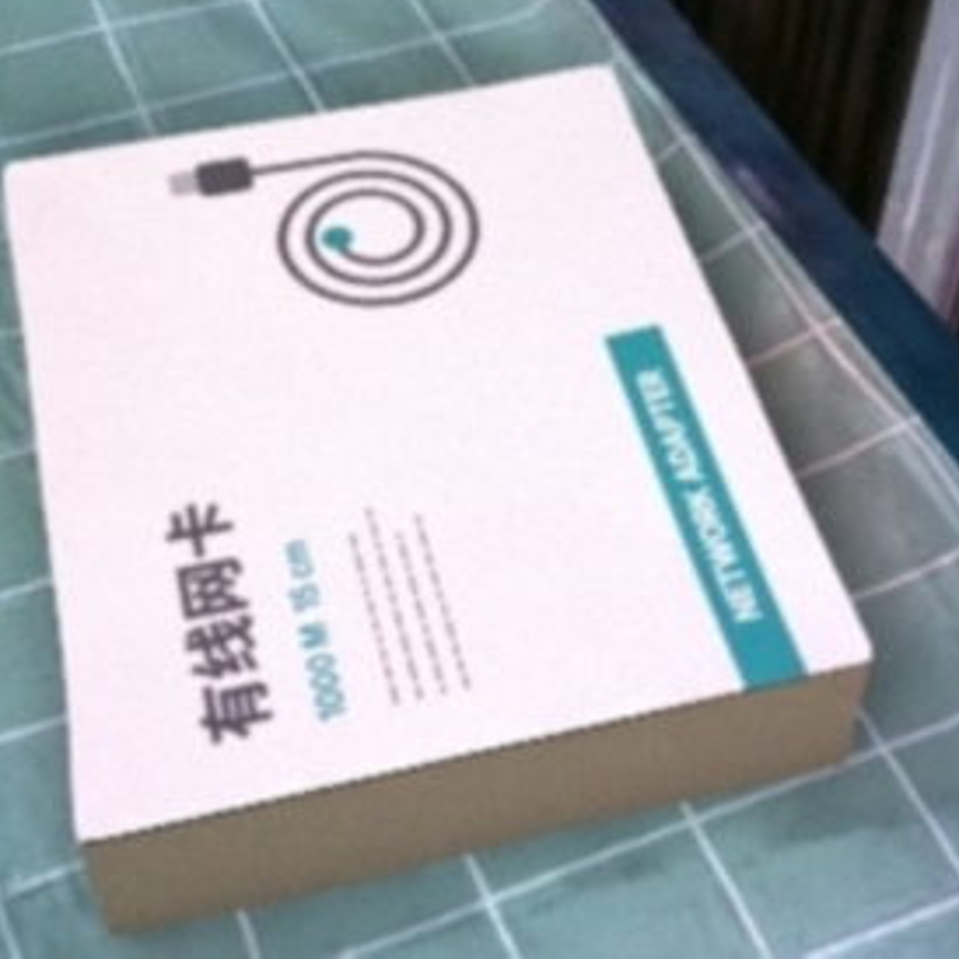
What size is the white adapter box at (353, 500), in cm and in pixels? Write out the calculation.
Real span ≈ 16.5 cm
Edge pixels: (49, 552), (772, 431)
Span in the image = sqrt((772 - 49)^2 + (552 - 431)^2) = 733 px
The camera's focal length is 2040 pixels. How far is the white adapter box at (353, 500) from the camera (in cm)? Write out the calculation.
Depth = focal length * real span / span in the image = 2040 * 16.5 / 733 = 45.9 cm
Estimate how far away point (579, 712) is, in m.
0.419
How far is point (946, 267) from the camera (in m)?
0.737
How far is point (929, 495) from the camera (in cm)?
51.2
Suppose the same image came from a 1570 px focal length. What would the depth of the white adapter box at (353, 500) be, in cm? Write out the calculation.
Depth = focal length * real span / span in the image = 1570 * 16.5 / 733 = 35.3 cm
